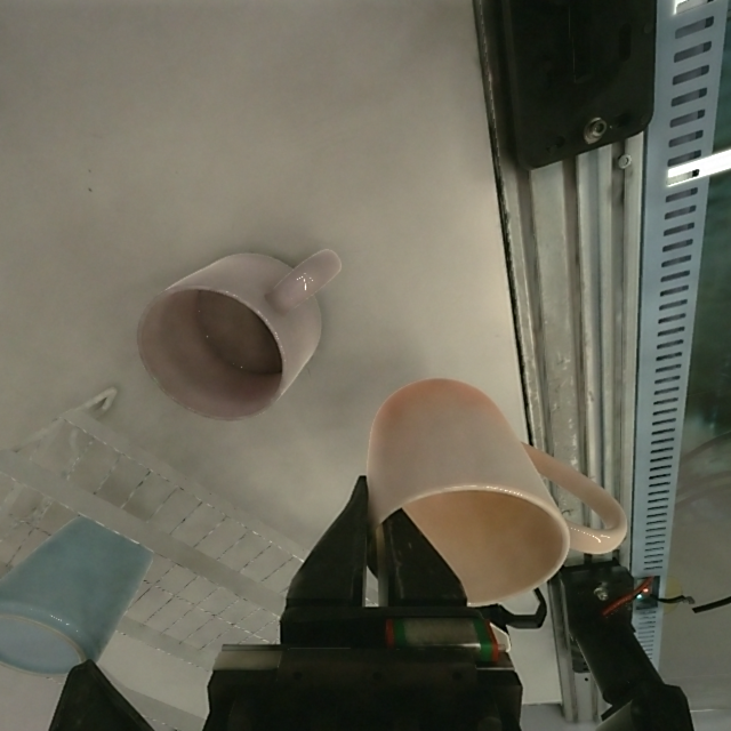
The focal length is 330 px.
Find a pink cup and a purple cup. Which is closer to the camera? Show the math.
Pink cup: at (503, 546), depth: about 17.6 cm
Purple cup: at (227, 327), depth: about 27.3 cm
Comparison: 17.6 < 27.3
Closer to the camera: pink cup
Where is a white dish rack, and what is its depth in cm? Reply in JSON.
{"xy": [209, 568], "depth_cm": 25.2}
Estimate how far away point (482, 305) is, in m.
0.26
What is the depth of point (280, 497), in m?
0.36
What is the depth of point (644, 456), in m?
0.31
